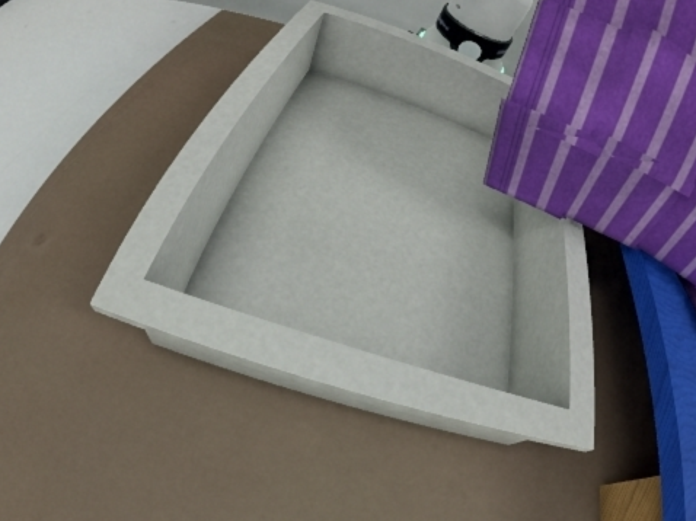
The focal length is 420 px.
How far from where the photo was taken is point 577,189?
0.275 meters

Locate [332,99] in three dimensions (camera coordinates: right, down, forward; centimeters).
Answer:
(-1.8, -16.9, 42.3)

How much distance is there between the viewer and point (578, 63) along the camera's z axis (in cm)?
22.5

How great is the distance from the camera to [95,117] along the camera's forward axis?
35.1cm

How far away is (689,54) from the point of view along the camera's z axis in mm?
180

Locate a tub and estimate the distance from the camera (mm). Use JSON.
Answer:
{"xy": [267, 271], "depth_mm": 302}

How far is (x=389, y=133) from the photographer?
1.362 ft

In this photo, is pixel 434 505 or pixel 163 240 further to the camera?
pixel 434 505

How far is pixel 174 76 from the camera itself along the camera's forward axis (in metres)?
0.399

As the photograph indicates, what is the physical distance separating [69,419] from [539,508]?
34.0 cm

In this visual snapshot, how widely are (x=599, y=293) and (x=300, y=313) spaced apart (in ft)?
1.014

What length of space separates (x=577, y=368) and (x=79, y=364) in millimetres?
326

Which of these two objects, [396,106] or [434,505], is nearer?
[434,505]

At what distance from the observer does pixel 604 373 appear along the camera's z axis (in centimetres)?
33.5

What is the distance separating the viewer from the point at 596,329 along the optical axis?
359mm

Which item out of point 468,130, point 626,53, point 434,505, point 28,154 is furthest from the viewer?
point 468,130

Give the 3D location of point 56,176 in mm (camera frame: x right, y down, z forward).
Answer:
(-255, -80, 306)

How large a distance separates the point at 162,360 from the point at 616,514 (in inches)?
14.26
